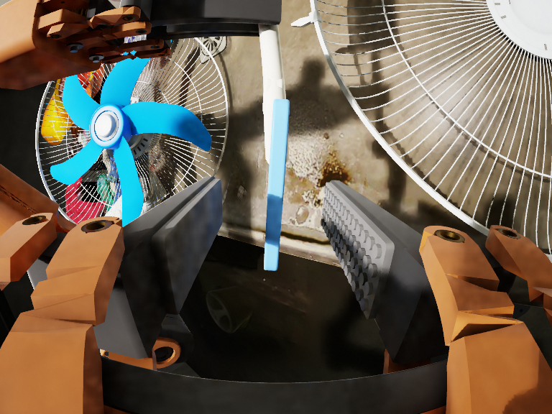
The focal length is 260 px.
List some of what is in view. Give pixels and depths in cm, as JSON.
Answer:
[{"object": "white electric fan", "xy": [134, 134], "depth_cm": 38.4}]

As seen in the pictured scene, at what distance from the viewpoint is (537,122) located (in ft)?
0.44

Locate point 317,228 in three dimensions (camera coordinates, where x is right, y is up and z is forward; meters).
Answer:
(0.052, -0.027, 0.318)

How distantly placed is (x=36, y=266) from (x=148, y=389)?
1.59 inches

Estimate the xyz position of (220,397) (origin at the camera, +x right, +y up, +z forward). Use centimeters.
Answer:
(-0.5, -1.6, 1.7)

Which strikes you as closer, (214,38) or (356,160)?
(356,160)

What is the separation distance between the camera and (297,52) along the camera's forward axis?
28.9 cm

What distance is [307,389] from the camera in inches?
0.70

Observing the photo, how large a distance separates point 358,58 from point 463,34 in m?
0.12

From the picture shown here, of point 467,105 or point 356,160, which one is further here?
point 356,160

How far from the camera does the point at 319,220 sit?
1.044 feet

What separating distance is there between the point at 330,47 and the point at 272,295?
1839 millimetres

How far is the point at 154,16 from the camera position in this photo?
93 millimetres

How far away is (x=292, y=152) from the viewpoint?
330 millimetres

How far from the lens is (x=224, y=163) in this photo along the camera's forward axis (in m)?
0.43

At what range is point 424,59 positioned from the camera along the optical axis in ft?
0.64

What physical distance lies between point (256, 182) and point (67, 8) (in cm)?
33.1
